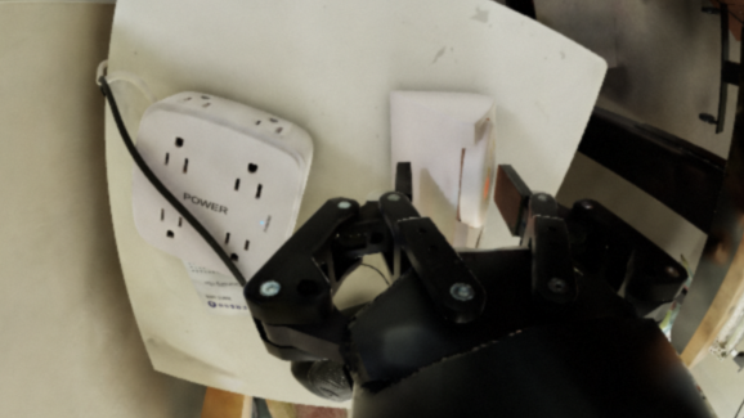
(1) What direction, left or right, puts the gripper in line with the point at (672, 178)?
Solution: right
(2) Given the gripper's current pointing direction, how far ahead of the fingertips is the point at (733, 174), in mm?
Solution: 77mm
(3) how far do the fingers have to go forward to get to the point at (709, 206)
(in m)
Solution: 0.111m
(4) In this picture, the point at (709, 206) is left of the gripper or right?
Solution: right
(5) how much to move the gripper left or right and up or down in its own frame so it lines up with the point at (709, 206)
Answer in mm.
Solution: right 404mm, then down 97mm
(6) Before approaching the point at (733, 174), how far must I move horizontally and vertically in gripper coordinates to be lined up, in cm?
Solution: right 38.1cm, then down 3.2cm
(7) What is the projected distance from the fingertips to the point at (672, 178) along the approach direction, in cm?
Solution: 19.2cm
